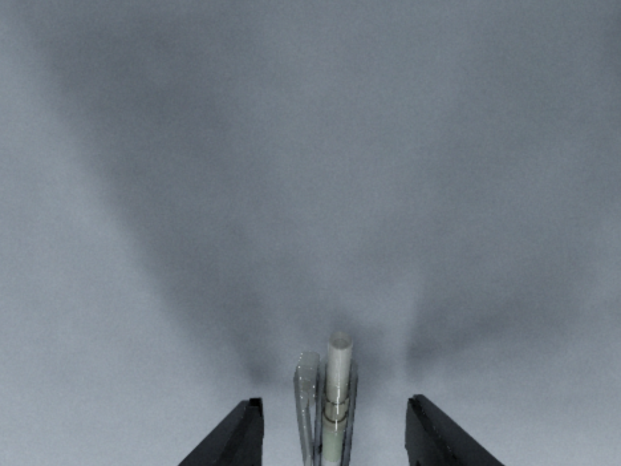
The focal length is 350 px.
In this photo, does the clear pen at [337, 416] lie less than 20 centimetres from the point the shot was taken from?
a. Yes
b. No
a. Yes
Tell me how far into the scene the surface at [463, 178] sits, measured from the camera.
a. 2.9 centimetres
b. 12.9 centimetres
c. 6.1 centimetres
c. 6.1 centimetres
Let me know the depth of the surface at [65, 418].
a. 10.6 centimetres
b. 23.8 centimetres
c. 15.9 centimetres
a. 10.6 centimetres
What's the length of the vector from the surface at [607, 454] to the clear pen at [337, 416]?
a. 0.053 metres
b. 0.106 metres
b. 0.106 metres
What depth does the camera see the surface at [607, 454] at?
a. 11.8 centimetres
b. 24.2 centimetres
a. 11.8 centimetres
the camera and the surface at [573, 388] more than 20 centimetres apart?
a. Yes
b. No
b. No
